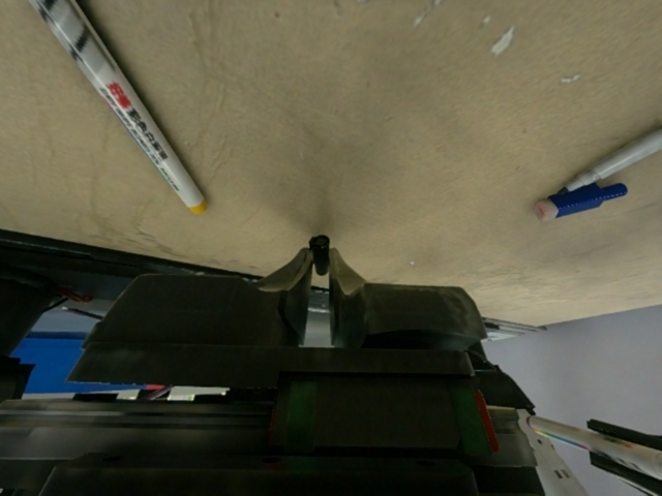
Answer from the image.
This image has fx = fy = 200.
The picture puts the blue pen cap at (542, 211) at a depth of 13.5 centimetres.
Subtracting the depth of the surface at (380, 78) from that of the short white pen at (599, 168) gives 3.1 centimetres.
The picture puts the surface at (542, 31) at a depth of 7.2 centimetres.
